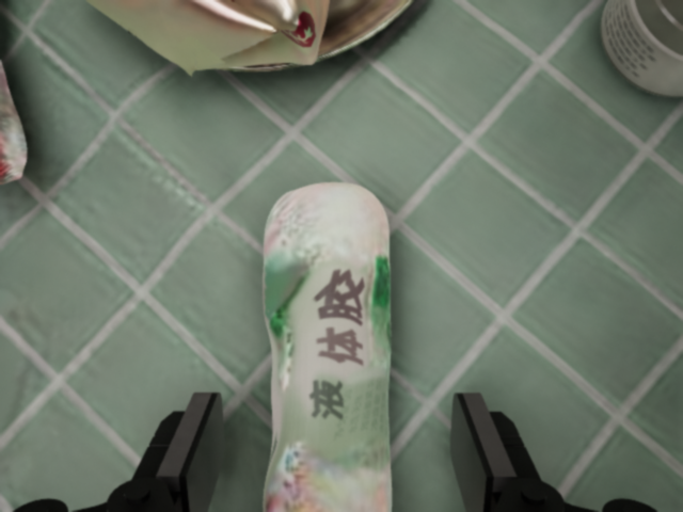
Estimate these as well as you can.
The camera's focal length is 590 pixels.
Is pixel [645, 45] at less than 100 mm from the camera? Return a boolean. false
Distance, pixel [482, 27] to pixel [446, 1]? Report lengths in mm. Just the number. 16
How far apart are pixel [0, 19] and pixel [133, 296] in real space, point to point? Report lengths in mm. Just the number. 111
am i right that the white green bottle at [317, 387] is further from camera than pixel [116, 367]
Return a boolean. false
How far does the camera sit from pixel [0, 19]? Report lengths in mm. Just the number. 211
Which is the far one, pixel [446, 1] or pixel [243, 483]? pixel [446, 1]
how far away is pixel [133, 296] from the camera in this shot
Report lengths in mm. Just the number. 197
